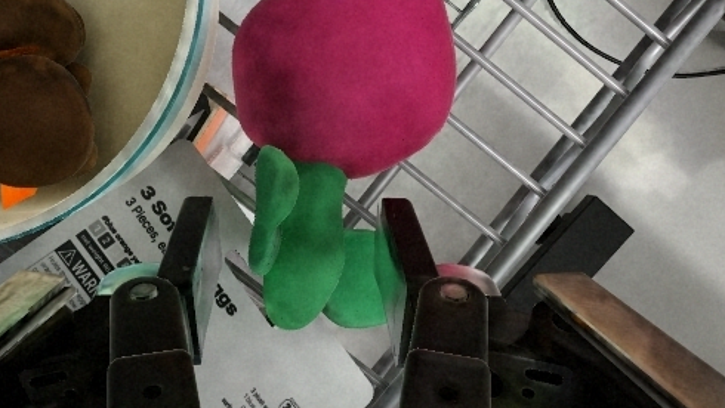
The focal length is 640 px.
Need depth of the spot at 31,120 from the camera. In camera coordinates, the spot at 31,120 has a depth of 153 mm.
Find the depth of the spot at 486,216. The range from the camera to the spot at 486,216 is 970 mm.
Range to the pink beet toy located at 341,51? The pink beet toy located at 341,51 is at a depth of 151 mm.
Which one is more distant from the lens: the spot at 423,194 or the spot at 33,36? Of the spot at 423,194 and the spot at 33,36, the more remote from the camera is the spot at 423,194.
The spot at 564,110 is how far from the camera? The range from the camera to the spot at 564,110 is 962 mm.
